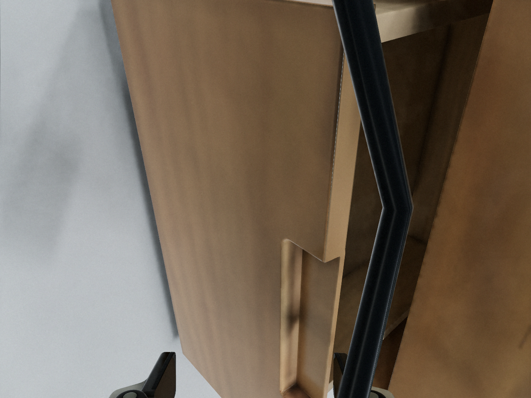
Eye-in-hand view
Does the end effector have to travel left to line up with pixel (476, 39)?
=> Nope
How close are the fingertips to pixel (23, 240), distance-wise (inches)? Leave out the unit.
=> 6.3
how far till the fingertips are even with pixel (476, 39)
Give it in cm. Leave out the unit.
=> 15.8
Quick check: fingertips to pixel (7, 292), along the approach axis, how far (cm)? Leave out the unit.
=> 5.1
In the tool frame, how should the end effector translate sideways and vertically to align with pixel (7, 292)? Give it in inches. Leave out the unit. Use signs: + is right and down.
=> [-6.2, -0.8]
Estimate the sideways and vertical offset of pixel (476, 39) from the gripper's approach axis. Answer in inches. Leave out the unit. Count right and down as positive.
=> [7.3, -8.2]
